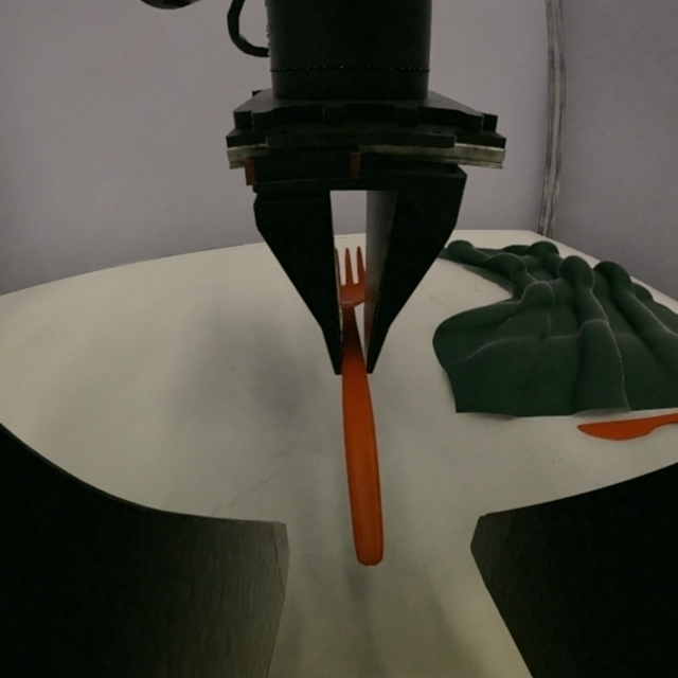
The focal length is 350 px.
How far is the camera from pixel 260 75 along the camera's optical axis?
43.5cm

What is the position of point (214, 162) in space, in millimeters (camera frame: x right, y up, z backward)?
(-197, 279, -487)

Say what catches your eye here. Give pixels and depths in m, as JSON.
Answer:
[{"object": "orange fork", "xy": [363, 521], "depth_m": 0.095}, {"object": "dark green napkin", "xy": [509, 344], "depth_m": 0.239}]

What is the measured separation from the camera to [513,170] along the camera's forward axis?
627 millimetres

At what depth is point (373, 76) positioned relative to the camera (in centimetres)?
8.3

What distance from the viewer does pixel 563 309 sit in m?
0.31

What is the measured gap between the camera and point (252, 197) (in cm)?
53.3

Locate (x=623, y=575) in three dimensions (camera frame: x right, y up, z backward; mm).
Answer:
(36, -30, -27)

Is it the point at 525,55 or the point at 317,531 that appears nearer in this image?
the point at 317,531

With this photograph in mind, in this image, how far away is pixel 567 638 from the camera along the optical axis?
32mm

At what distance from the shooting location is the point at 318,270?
0.352 ft

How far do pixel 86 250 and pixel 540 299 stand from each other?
2.169ft

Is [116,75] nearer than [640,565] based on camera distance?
No

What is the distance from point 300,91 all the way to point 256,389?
17.5cm

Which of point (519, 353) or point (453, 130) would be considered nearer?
point (453, 130)

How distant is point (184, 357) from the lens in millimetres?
254

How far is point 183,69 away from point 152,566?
24.18 inches

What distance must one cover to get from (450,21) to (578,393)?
670mm
